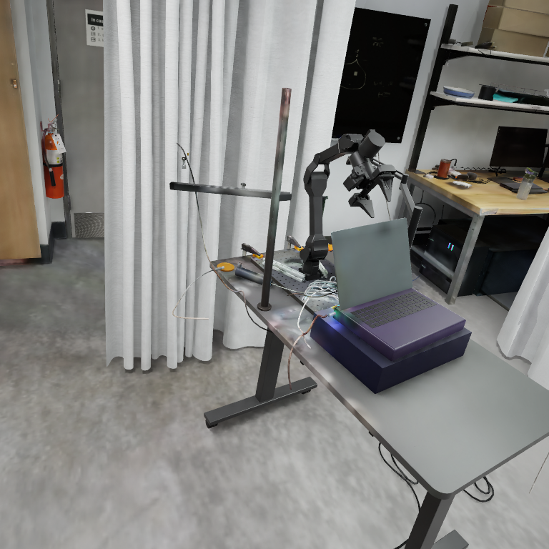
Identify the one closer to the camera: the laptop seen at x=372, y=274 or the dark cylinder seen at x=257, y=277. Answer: laptop
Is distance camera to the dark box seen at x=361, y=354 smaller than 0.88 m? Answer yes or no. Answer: no
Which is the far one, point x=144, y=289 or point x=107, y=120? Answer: point x=144, y=289
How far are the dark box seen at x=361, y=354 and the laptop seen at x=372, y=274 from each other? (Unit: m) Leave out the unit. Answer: 0.29
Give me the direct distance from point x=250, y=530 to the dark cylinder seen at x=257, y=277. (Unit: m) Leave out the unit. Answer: 0.98
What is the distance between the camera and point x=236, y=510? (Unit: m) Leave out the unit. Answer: 1.88
